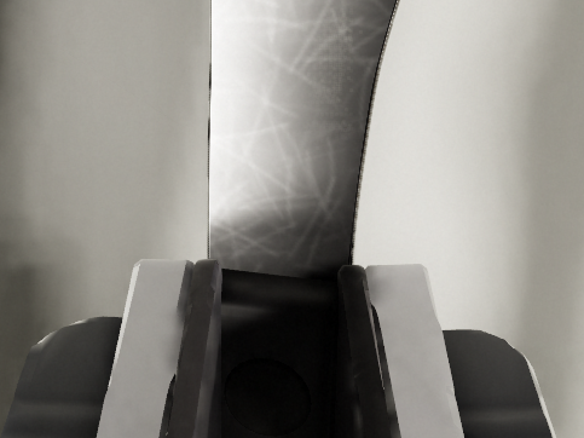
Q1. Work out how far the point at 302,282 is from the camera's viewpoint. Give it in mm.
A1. Roughly 100mm.

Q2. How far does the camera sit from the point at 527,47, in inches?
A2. Roughly 5.0in.

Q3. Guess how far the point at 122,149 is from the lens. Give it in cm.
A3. Roughly 14.3cm.

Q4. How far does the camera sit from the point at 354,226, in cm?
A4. Roughly 9.8cm.

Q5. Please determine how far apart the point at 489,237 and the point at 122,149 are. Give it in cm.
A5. Roughly 4.2cm.

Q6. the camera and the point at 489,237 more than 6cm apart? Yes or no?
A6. Yes.

